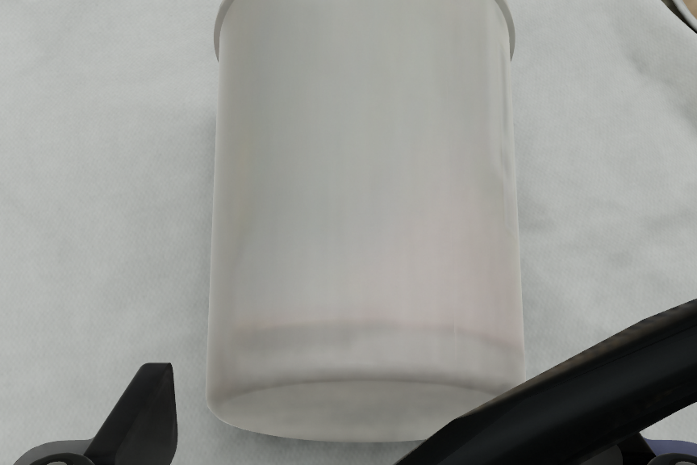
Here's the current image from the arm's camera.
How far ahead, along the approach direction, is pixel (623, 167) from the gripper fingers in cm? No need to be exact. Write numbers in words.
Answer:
twelve centimetres
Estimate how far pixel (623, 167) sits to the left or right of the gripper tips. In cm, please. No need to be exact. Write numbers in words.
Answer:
right: ten centimetres
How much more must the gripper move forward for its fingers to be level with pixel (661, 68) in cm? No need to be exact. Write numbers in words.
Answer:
fourteen centimetres
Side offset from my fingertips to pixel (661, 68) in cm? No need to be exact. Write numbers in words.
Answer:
right: twelve centimetres
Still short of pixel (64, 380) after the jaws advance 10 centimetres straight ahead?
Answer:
nope
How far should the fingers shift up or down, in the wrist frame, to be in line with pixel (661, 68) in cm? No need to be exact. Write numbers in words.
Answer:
up: seven centimetres
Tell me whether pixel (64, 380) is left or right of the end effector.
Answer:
left
